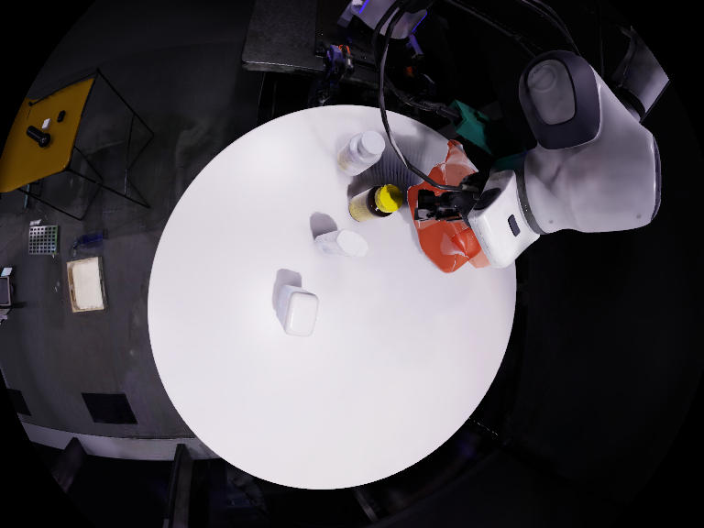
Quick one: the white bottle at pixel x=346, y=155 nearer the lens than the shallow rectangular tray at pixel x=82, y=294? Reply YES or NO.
YES
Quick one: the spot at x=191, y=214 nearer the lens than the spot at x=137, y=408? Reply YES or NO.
YES
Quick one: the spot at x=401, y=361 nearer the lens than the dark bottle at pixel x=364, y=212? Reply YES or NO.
NO
